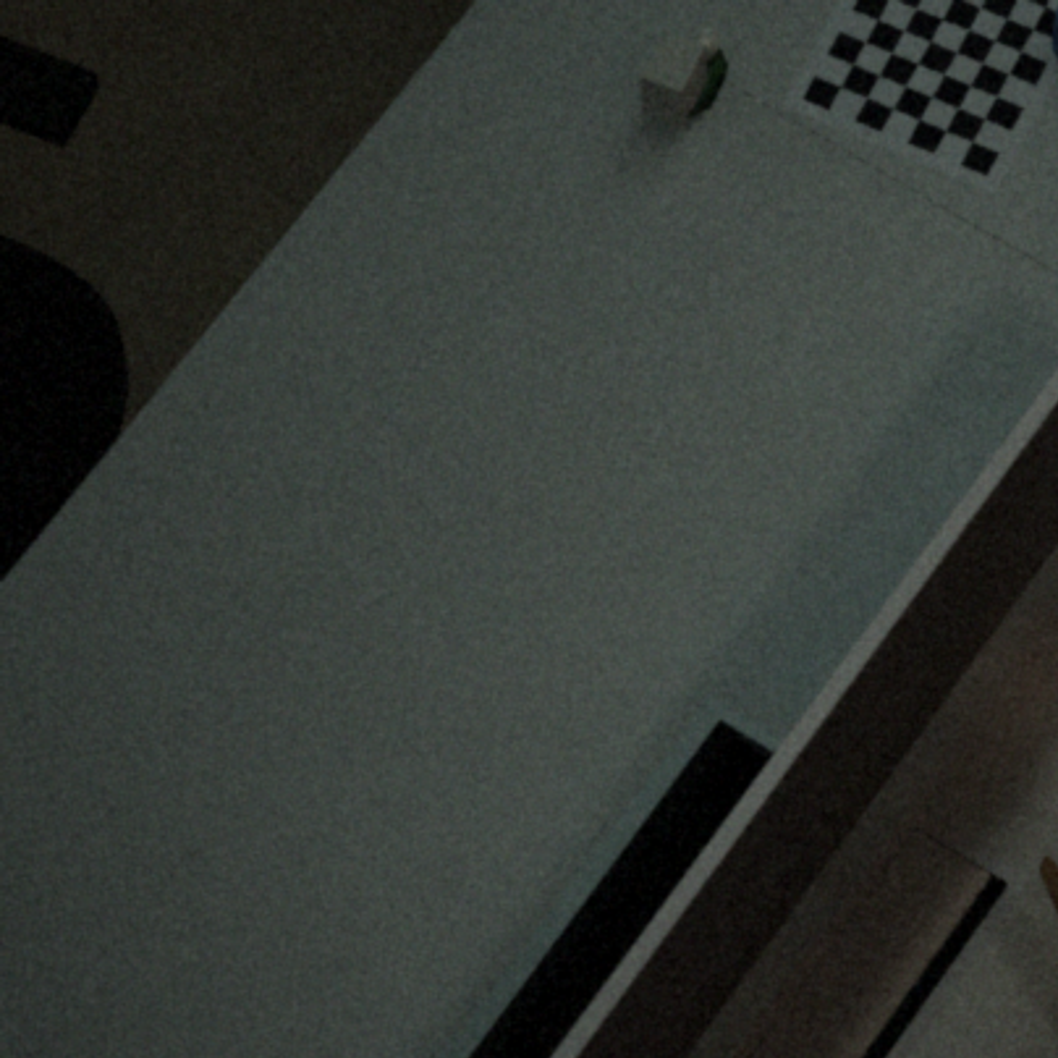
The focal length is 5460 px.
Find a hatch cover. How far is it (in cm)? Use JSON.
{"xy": [881, 944], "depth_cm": 452.8}
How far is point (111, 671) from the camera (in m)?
4.63
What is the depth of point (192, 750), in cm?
459.8
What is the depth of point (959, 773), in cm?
459.7
